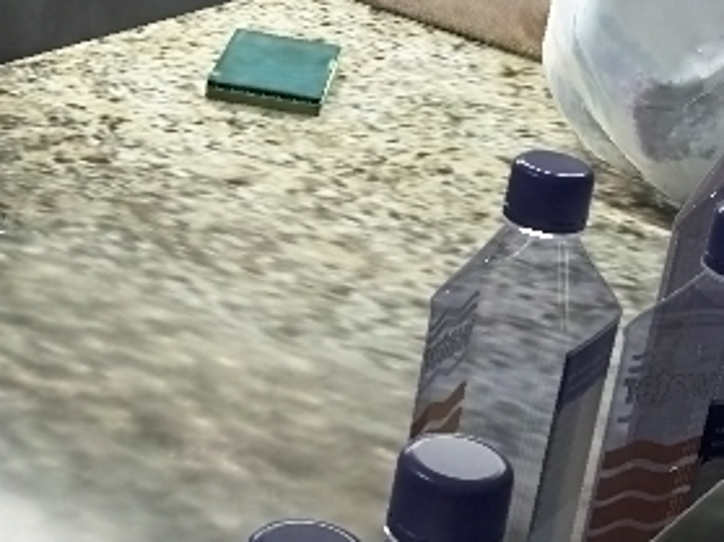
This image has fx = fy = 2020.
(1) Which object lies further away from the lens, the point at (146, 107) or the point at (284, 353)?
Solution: The point at (146, 107)
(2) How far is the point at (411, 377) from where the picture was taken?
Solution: 97.3 centimeters
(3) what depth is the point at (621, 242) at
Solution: 116.7 centimeters
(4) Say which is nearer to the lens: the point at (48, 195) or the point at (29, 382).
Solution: The point at (29, 382)
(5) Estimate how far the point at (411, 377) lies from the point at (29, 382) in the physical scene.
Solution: 18.5 centimeters
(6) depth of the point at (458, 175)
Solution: 122.8 centimeters
